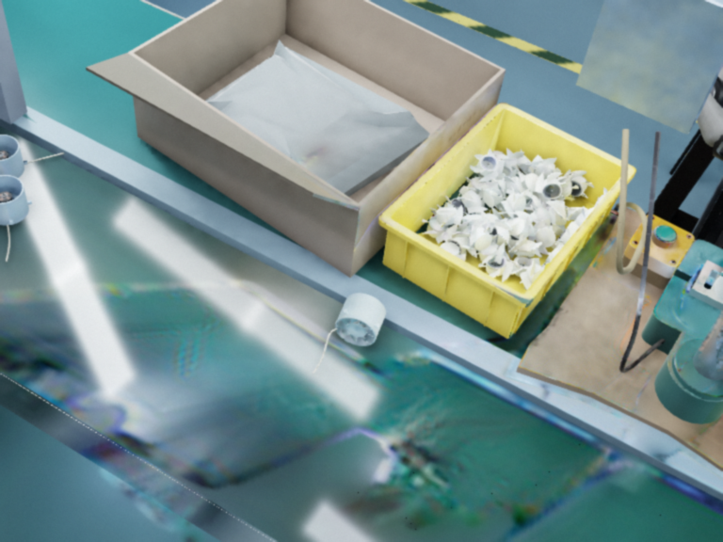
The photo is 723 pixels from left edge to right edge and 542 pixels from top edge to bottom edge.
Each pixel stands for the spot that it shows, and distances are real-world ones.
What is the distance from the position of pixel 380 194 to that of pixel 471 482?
13.56 inches

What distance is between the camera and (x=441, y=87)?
133.5 centimetres

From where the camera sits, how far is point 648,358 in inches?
44.28

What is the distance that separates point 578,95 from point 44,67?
165.3 cm

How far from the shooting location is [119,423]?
1.026 metres

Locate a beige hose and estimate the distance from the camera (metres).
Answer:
(624, 158), 0.997 metres

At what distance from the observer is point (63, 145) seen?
1.274m

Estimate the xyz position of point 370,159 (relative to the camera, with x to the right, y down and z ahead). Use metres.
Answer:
(0.012, -0.148, 1.254)

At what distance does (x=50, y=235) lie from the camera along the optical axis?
118.5 centimetres

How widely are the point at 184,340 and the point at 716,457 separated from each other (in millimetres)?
617

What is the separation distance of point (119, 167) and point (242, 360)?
34.8 cm

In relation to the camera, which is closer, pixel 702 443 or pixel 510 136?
pixel 702 443

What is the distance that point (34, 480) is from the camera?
3.142 ft

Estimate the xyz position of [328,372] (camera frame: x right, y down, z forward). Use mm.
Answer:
(-39, 117, 1093)

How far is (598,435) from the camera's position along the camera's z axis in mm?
1070

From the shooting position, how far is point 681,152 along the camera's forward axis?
2.507 metres

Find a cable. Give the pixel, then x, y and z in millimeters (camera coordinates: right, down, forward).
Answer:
(656,141), at (299, -131, 954)

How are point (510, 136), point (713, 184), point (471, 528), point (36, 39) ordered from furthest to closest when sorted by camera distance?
point (713, 184) > point (36, 39) > point (510, 136) > point (471, 528)

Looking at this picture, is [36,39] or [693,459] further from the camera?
[36,39]

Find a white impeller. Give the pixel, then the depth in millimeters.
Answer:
[454, 217], 1210 millimeters
